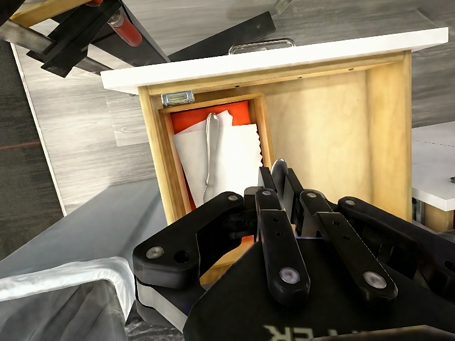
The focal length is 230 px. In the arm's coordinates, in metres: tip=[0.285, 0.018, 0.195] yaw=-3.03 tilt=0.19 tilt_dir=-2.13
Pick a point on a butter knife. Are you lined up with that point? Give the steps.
Butter knife: pixel (212, 122)
Spot straight below the gripper: (237, 140)
Gap right in the image ≈ -0.041 m
Gap up in the image ≈ 0.028 m
Image right, in the arm's axes = (cos(yaw), sin(yaw)) = (cos(-3.03), sin(-3.03)) = (-0.994, -0.111)
Image up, in the arm's axes = (-sin(yaw), cos(yaw)) = (0.111, -0.994)
Move = gap right * image right + gap up * image up = -0.041 * (-0.994, -0.111) + 0.028 * (0.111, -0.994) = (0.044, -0.023) m
Goal = tip + move = (0.285, 0.018) + (0.044, -0.023) = (0.329, -0.005) m
Distance to move = sqrt(0.044^2 + (-0.023)^2) = 0.050 m
Lined up (within 0.02 m)? 0.050 >= 0.02, so no
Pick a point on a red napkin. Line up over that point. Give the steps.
Red napkin: pixel (192, 116)
Spot straight below the gripper: (237, 140)
Gap right in the image ≈ -0.074 m
Gap up in the image ≈ 0.035 m
Image right, in the arm's axes = (cos(yaw), sin(yaw)) = (cos(-3.03), sin(-3.03)) = (-0.994, -0.111)
Image up, in the arm's axes = (-sin(yaw), cos(yaw)) = (0.111, -0.994)
Move = gap right * image right + gap up * image up = -0.074 * (-0.994, -0.111) + 0.035 * (0.111, -0.994) = (0.077, -0.027) m
Goal = tip + move = (0.285, 0.018) + (0.077, -0.027) = (0.362, -0.009) m
Distance to move = sqrt(0.077^2 + (-0.027)^2) = 0.082 m
Lined up before the move (within 0.02 m)? 0.082 >= 0.02, so no
